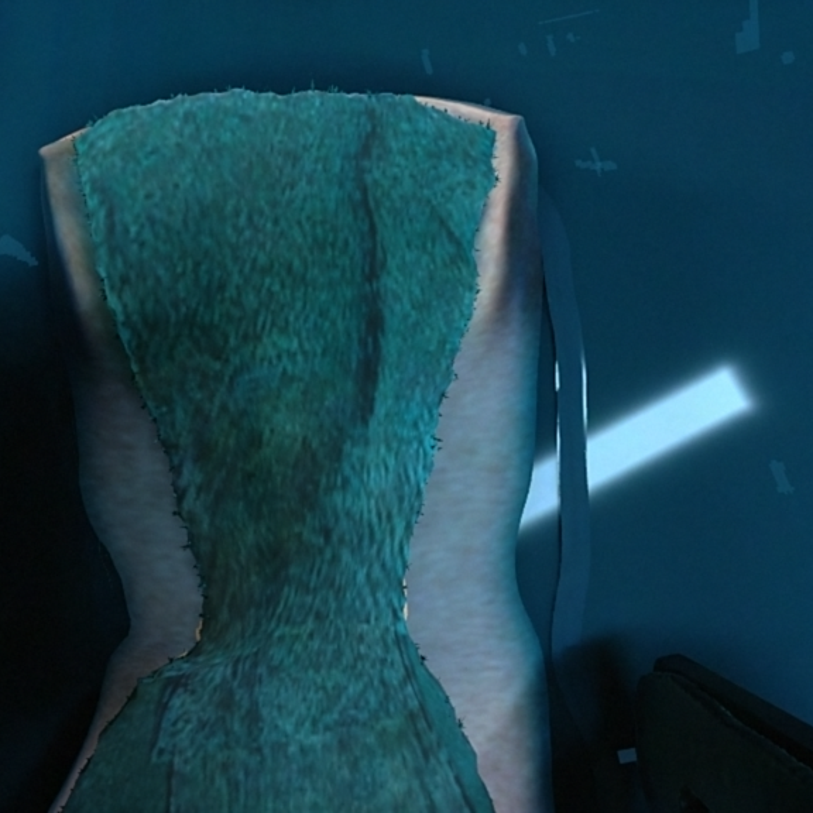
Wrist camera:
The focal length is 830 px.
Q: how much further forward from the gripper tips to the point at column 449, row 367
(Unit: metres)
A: 0.014 metres
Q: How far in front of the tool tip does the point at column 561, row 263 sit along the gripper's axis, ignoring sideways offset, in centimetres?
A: 3.3 centimetres
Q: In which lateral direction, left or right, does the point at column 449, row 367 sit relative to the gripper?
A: right
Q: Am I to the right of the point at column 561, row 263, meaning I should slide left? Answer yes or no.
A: no
